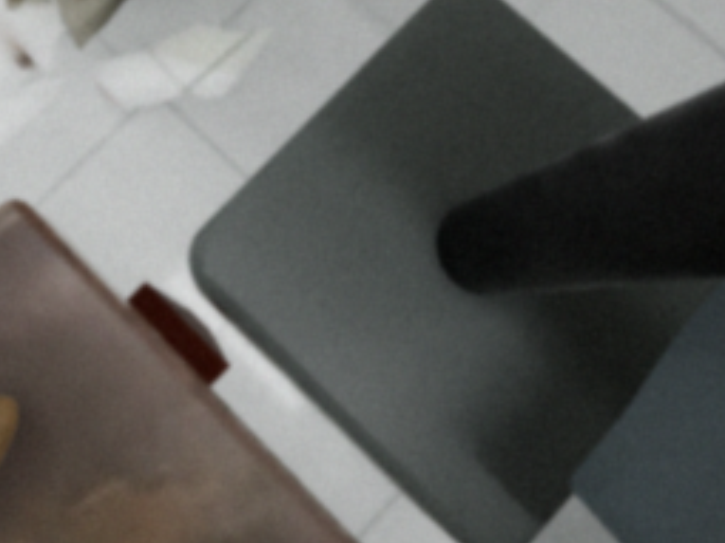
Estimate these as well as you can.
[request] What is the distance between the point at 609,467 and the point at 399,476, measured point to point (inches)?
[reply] 10.2 inches
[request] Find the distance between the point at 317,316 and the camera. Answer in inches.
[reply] 28.1 inches
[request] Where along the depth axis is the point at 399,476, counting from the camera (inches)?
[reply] 28.8 inches
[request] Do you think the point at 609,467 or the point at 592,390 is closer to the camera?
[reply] The point at 609,467
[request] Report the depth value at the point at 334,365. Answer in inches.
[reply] 28.1 inches
